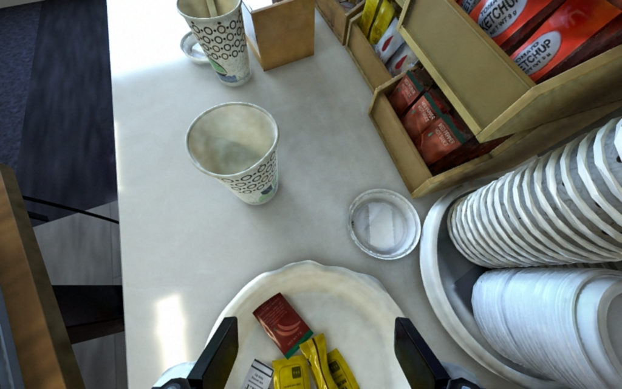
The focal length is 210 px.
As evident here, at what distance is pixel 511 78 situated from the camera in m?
0.15

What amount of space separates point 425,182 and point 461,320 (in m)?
0.15

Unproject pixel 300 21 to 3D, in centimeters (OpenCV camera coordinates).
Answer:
(-1.7, -28.6, 35.4)

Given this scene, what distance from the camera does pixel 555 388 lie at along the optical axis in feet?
0.65

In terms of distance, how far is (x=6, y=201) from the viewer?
15.43 inches

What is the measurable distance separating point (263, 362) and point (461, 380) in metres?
0.22

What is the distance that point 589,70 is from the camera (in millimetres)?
130

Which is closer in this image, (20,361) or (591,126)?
(591,126)

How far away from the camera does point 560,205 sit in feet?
0.47

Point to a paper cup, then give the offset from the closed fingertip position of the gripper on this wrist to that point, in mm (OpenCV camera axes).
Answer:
[239, 131], offset (-87, -149, 123)

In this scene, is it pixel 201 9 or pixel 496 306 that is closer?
pixel 496 306

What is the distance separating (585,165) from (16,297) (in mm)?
683

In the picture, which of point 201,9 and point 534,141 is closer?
point 534,141

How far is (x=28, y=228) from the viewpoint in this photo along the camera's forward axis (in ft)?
1.29

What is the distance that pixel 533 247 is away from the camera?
0.585 feet

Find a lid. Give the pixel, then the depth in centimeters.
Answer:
[377, 233], 27.8 centimeters

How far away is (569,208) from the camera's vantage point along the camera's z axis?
5.63 inches

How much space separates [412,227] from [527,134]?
0.474 feet

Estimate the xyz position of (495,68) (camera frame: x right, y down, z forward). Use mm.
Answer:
(138, -94, 160)
